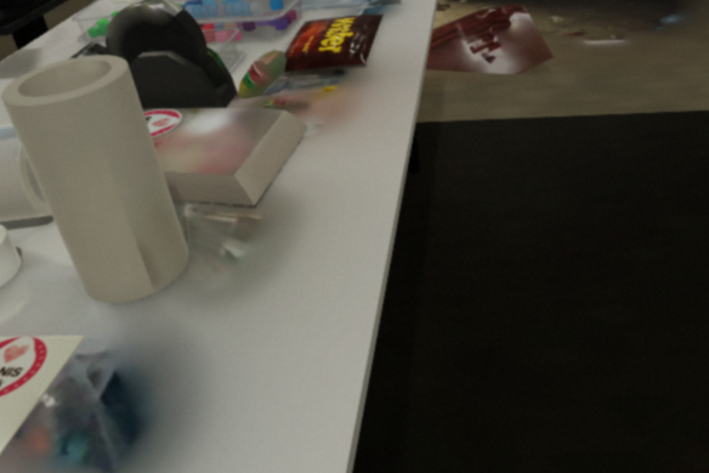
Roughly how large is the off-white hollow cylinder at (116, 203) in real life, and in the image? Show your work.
Physical size ≈ 16.6 cm
Endpoints: (56, 62), (155, 292)
Size in pixels = √((155 - 56)² + (292 - 62)²) = 250 px
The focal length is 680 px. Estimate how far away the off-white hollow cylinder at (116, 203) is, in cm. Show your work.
Distance from the camera = focal length · physical size / size in pixels = 680 · 16.6 / 250 = 45.2 cm
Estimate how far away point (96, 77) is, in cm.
45.2
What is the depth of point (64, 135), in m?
0.40
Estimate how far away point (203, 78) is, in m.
0.69
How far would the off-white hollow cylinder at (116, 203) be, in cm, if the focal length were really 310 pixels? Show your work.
Distance from the camera = focal length · physical size / size in pixels = 310 · 16.6 / 250 = 20.6 cm
